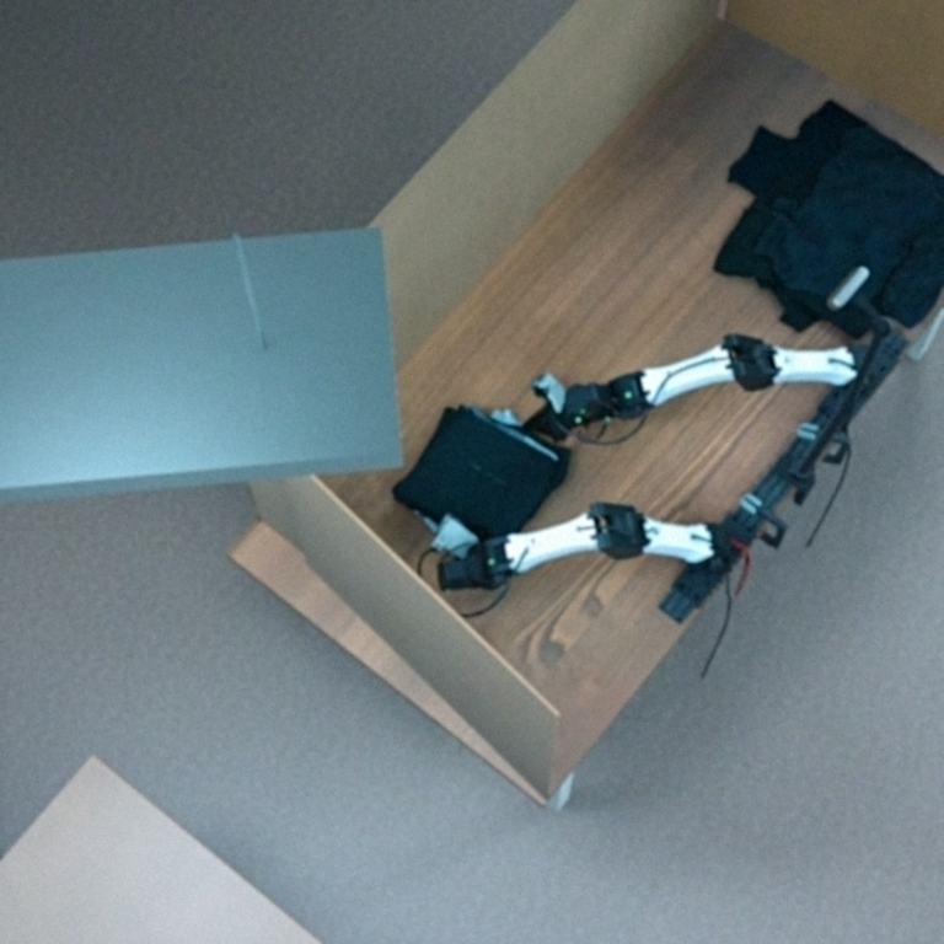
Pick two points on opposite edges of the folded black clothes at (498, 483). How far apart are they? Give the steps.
Real span ≈ 27.1 cm
Opposite edges: (423, 449), (542, 504)
Span in the image = √((542 − 423)² + (504 − 449)²) = 131 px
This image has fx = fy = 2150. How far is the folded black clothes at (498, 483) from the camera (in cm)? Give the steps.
Depth = focal length × real span / span in the image = 2150 × 27.1 / 131 = 444.8 cm
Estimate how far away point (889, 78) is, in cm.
468.6
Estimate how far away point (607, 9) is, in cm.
419.9
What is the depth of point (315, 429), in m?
2.40
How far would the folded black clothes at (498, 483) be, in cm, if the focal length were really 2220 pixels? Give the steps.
Depth = focal length × real span / span in the image = 2220 × 27.1 / 131 = 459.3 cm
